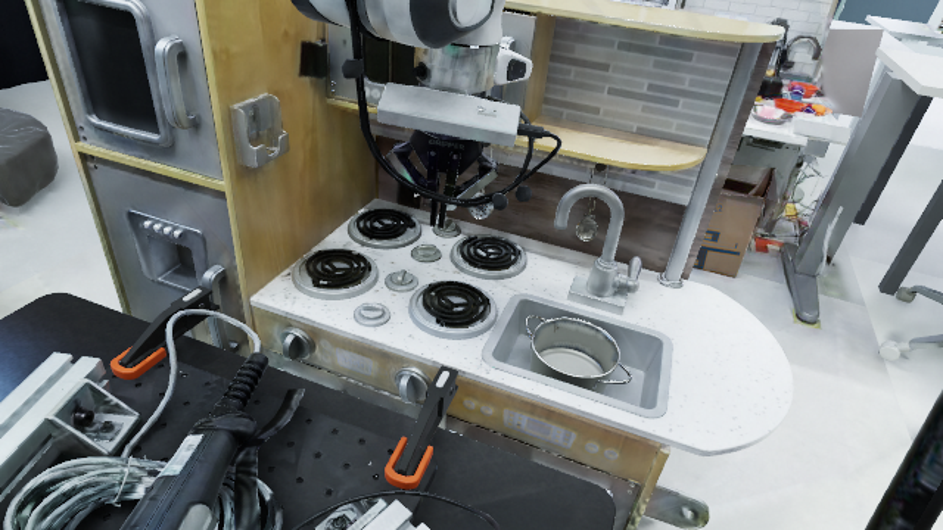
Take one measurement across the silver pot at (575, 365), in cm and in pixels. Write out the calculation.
Physical size ≈ 14.6 cm
Opposite edges: (529, 337), (627, 368)
Apparent size = √((627 - 529)² + (368 - 337)²) = 103 px
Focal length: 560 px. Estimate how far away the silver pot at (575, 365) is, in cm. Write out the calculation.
Depth = focal length × physical size / apparent size = 560 × 14.6 / 103 = 79.4 cm
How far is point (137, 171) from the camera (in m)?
0.788
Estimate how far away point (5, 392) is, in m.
0.476
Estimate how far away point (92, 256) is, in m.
1.830
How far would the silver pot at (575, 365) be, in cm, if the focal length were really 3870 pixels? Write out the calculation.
Depth = focal length × physical size / apparent size = 3870 × 14.6 / 103 = 548.6 cm
